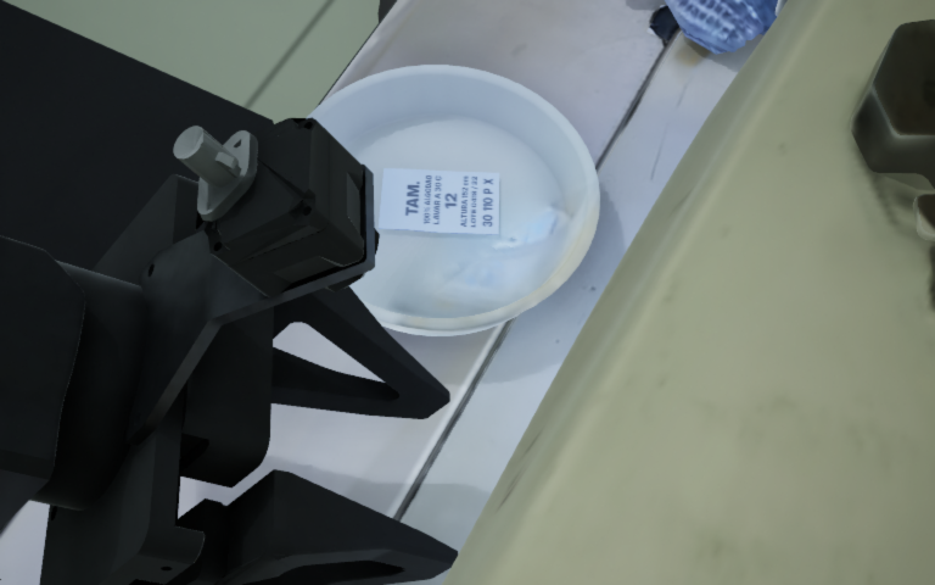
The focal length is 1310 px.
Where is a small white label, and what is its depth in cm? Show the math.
Position in the image: (403, 194)
Opposite edges: (381, 199), (498, 204)
Span in the image = √((498 − 381)² + (204 − 199)²) = 117 px
Actual span ≈ 4.1 cm
Distance = focal length × actual span / span in the image = 1310 × 4.1 / 117 = 45.9 cm
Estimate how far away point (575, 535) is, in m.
0.179
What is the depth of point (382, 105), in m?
0.476
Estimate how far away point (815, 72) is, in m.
0.224
